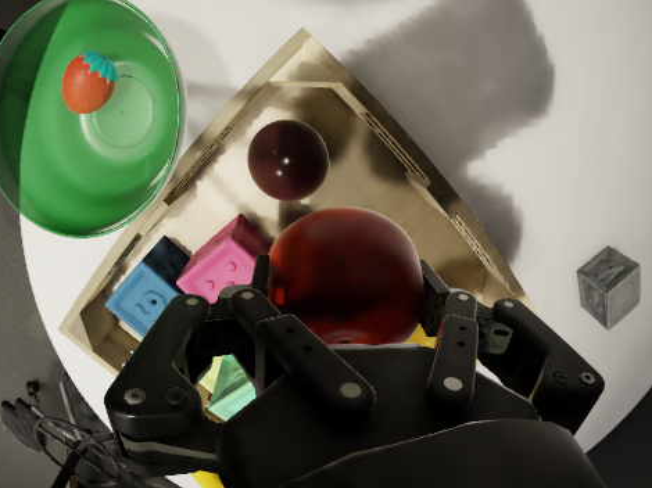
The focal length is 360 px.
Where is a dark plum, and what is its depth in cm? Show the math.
Pixel: (294, 172)
Edge pixels: (288, 119), (288, 201)
Size in pixels = 201 - 119 = 82 px
Real size ~ 5.1 cm
Distance = focal length * real size / size in pixels = 360 * 5.1 / 82 = 22.4 cm
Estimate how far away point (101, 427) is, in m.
1.441
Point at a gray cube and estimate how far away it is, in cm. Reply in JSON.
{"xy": [615, 280], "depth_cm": 23.5}
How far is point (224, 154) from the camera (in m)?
0.257
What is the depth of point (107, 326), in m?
0.296
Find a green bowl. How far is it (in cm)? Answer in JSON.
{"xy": [29, 112], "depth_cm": 21.2}
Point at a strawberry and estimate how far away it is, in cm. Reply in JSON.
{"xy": [90, 75], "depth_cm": 20.4}
